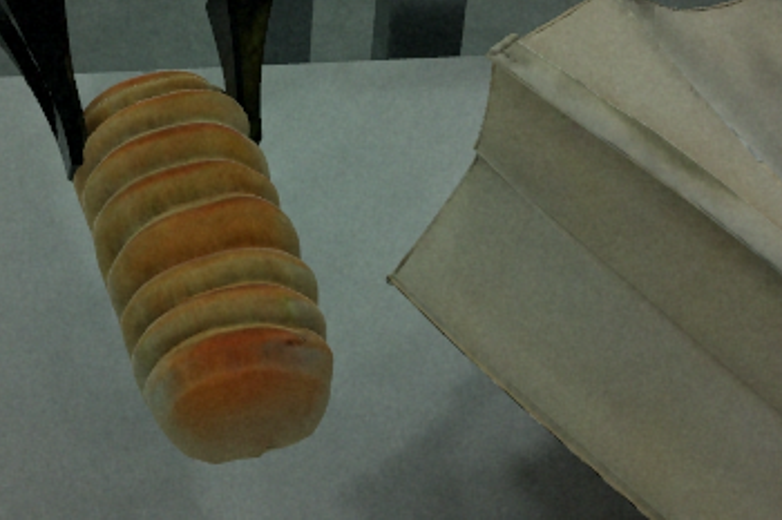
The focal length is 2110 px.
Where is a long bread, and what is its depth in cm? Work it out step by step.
Location: (255, 387)
Edge pixels: (109, 295), (296, 234)
Span in the image = sqrt((296 - 109)^2 + (295 - 234)^2) = 197 px
Physical span ≈ 6.5 cm
Depth = focal length * physical span / span in the image = 2110 * 6.5 / 197 = 69.6 cm
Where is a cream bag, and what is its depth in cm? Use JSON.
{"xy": [727, 400], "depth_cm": 70.0}
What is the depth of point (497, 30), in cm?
241.0
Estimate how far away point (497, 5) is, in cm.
245.1
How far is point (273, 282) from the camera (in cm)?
68.0
